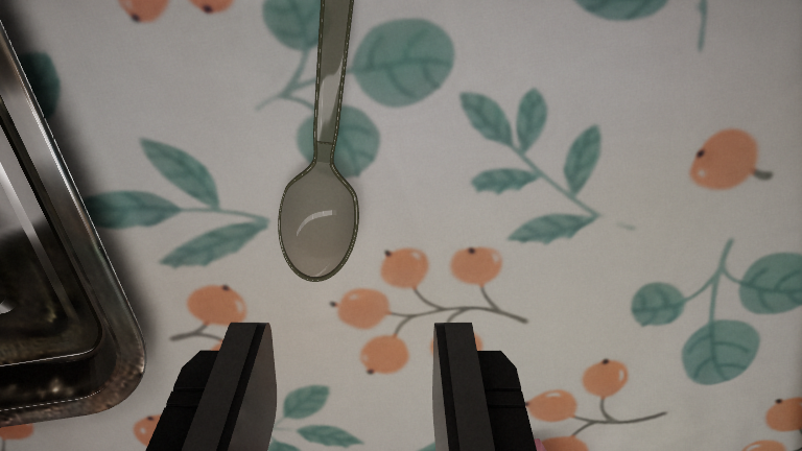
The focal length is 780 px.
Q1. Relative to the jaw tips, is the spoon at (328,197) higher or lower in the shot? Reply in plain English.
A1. In the shot, the spoon at (328,197) appears higher than the jaw tips.

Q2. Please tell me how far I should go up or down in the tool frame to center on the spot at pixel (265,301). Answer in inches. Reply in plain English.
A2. In the gripper's frame, the vertical correction needed to align with the spot at pixel (265,301) is 3.5 inches down.

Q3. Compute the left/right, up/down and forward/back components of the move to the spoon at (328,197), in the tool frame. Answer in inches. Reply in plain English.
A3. The hand-frame displacement from the fingertips to the spoon at (328,197) is 0.8 inches to the left, 1.5 inches down and 6.4 inches forward.

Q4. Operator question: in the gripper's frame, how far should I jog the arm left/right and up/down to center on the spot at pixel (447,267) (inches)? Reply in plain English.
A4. To line the gripper up with the spot at pixel (447,267) in its own frame, it should move 1.1 inches to the right and 2.8 inches down.

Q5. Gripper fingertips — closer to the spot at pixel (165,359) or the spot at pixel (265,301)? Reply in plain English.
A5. Looking at the spot at pixel (165,359) and the spot at pixel (265,301), the one closer to the robot's fingers is the spot at pixel (265,301).

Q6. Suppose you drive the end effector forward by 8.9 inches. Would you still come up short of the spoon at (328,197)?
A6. No

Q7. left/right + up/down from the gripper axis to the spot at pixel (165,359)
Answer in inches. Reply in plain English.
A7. The in-plane displacement from the gripper axis to the spot at pixel (165,359) amounts to 3.8 inches to the left and 4.8 inches down.

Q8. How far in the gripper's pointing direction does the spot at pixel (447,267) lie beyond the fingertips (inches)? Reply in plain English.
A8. The forward distance from the fingertips along the tool axis to the spot at pixel (447,267) is 6.4 inches.

